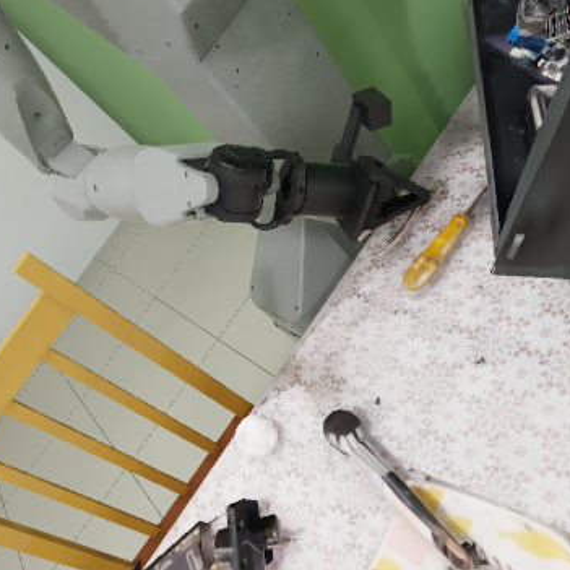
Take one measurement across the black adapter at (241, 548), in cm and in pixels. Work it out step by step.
Real size: about 5.7 cm
Endpoints: (214, 534), (269, 562)
Size in the image = sqrt((269 - 214)^2 + (562 - 534)^2) = 62 px
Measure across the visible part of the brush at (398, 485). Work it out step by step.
Real size: about 16.6 cm
Endpoints: (328, 415), (472, 559)
Size in the image = sqrt((472 - 328)^2 + (559 - 415)^2) = 204 px
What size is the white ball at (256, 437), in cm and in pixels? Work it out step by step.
Real size: about 4.4 cm
Endpoints: (256, 414), (256, 456)
Size in the image = 456 - 414 = 42 px
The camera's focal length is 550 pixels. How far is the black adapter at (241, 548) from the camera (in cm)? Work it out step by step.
Depth = focal length * real size / size in the image = 550 * 5.7 / 62 = 50.6 cm
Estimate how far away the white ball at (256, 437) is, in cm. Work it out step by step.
Depth = focal length * real size / size in the image = 550 * 4.4 / 42 = 57.6 cm
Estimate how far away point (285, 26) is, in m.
0.806
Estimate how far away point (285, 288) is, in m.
1.267
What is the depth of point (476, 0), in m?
0.590
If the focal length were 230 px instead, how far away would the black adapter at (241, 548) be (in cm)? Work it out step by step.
Depth = focal length * real size / size in the image = 230 * 5.7 / 62 = 21.1 cm
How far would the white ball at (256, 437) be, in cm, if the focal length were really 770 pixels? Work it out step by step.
Depth = focal length * real size / size in the image = 770 * 4.4 / 42 = 80.7 cm
